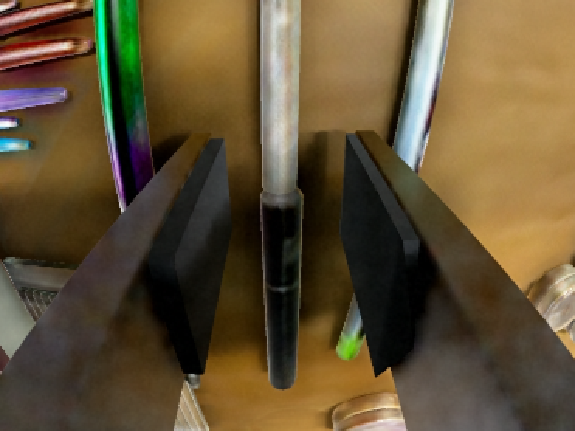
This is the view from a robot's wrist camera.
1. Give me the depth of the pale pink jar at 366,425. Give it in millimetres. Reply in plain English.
The depth of the pale pink jar at 366,425 is 139 mm.
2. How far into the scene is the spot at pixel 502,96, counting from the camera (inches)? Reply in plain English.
In camera coordinates, the spot at pixel 502,96 has a depth of 3.3 in.
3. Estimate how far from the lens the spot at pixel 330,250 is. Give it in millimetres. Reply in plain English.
The spot at pixel 330,250 has a depth from the camera of 107 mm.
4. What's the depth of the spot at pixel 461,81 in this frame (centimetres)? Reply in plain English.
The spot at pixel 461,81 sits 8.1 cm from the camera.
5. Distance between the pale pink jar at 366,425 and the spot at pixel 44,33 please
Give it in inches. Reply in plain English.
The estimated distance from the spot at pixel 44,33 to the pale pink jar at 366,425 is 7.4 in.
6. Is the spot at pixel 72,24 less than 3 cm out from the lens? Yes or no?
no
